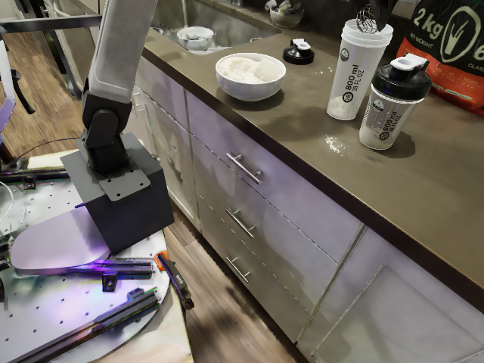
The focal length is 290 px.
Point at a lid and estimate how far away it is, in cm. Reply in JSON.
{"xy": [408, 85], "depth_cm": 47.5}
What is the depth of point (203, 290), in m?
1.312
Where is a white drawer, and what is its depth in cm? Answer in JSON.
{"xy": [221, 237], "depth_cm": 116.0}
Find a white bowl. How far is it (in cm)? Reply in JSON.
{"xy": [240, 90], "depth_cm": 63.1}
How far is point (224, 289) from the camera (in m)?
1.321
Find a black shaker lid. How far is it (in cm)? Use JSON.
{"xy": [305, 57], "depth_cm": 84.1}
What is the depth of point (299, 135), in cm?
60.7
